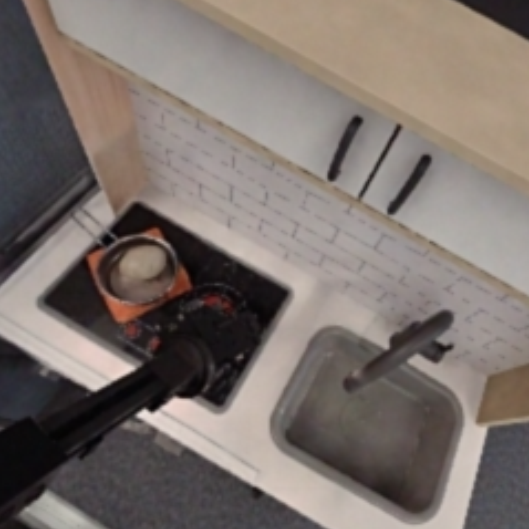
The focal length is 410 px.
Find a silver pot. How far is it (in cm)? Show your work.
Pixel: (120, 286)
Edges: (105, 294), (127, 237)
Apparent size = sqrt((127 - 105)^2 + (294 - 237)^2) = 61 px
Actual size ≈ 8.3 cm
Distance = focal length * actual size / apparent size = 410 * 8.3 / 61 = 55.8 cm
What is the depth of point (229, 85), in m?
0.31
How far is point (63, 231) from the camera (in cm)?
57.5
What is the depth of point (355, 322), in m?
0.61
